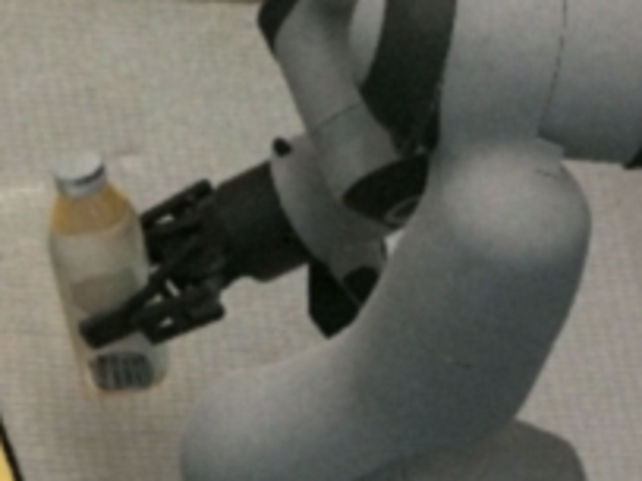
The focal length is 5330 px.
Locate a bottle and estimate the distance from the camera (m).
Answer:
[111,231], 3.571 m

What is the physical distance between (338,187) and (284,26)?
11.0 centimetres

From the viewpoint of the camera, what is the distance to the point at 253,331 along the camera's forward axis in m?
3.86

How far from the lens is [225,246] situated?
11.746 ft

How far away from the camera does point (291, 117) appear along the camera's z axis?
13.271ft

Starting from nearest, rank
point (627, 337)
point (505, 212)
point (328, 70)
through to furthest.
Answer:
1. point (505, 212)
2. point (328, 70)
3. point (627, 337)

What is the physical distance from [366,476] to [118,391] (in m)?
0.48

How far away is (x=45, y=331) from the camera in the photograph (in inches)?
149.67

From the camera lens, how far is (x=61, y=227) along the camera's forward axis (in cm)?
357.4

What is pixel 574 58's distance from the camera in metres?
3.05

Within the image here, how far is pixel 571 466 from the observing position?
3.27 m

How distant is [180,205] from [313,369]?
46.5cm

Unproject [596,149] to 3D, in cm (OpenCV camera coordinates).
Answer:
(15.9, -5.3, 307.9)

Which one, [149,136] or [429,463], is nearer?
[429,463]

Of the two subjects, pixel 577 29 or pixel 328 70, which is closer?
pixel 577 29

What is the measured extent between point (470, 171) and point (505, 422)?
0.19m

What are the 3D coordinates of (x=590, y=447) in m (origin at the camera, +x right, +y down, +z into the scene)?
(0.195, 0.151, 3.870)

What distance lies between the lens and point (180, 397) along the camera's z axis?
3.79 m
